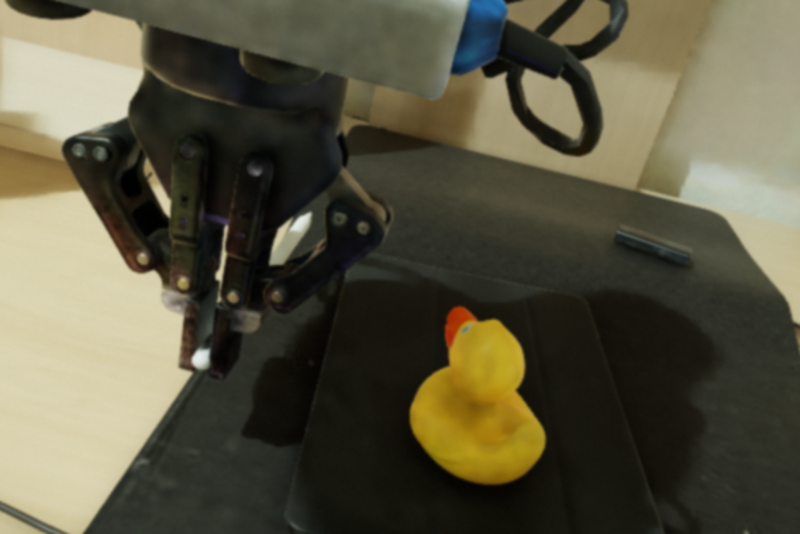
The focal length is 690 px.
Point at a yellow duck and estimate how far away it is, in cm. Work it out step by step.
Position in the image: (476, 386)
Edge pixels: (457, 476), (514, 337)
Size in pixels = sqrt((514 - 457)**2 + (476 - 337)**2) = 150 px
Actual size ~ 7.0 cm
Distance from the camera = focal length * actual size / size in pixels = 690 * 7.0 / 150 = 32.2 cm
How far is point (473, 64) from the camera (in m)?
0.157
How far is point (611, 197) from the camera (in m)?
0.702
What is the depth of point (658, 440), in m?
0.407
